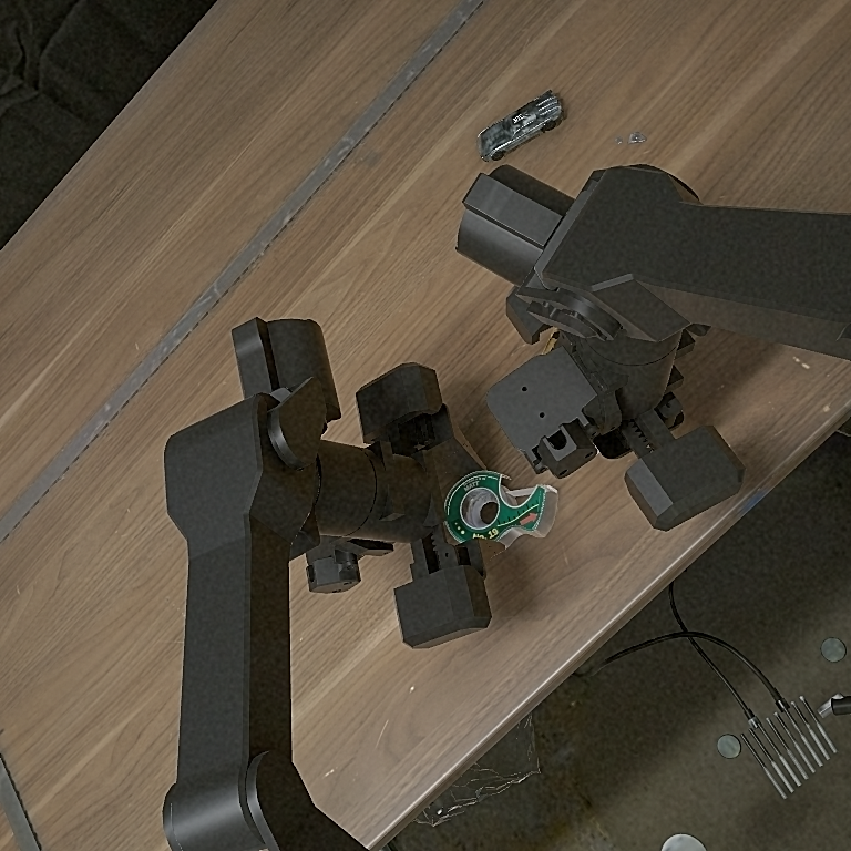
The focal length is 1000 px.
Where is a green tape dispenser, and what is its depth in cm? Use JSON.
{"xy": [541, 499], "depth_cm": 70.8}
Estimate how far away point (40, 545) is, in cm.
94.2
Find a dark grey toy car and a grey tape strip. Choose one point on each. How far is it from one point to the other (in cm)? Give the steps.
Dark grey toy car: at (520, 127), depth ≈ 80.1 cm
Grey tape strip: at (463, 10), depth ≈ 87.5 cm
Offset in the image plane ≈ 13.2 cm
Depth offset = 87.5 − 80.1 = 7.4 cm
Total distance = √(offset in the image plane² + depth offset²) = √(13.2² + 7.4²) = 15.1 cm
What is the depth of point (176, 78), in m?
1.020
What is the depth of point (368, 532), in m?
0.616
